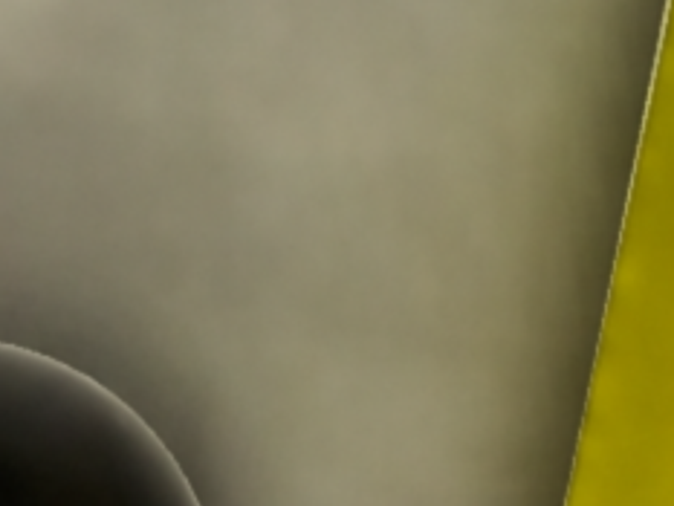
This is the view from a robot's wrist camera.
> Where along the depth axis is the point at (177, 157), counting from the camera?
19.1cm
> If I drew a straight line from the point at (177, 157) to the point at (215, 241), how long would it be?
0.8cm
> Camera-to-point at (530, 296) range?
19.0cm
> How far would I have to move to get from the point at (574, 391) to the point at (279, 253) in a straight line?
2.7cm
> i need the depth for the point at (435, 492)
19.3cm
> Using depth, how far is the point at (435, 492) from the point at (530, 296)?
1.8cm
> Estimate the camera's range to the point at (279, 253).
19.1cm
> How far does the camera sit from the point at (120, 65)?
19.1cm
